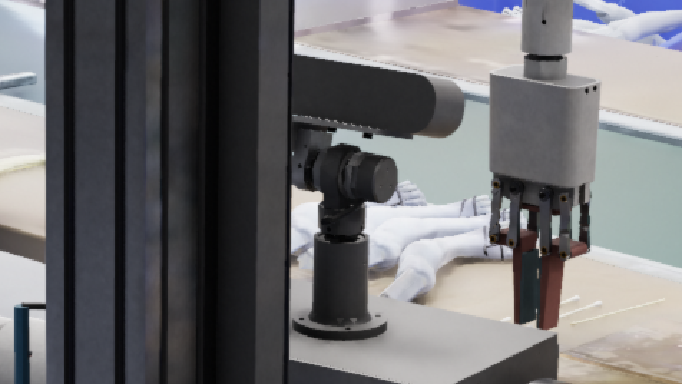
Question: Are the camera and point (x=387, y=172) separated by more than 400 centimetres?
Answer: no

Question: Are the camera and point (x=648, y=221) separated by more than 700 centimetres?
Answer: no

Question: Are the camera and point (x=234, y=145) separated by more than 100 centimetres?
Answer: yes

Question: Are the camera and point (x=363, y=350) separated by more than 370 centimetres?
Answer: no

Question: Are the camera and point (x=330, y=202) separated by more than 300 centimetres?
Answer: no

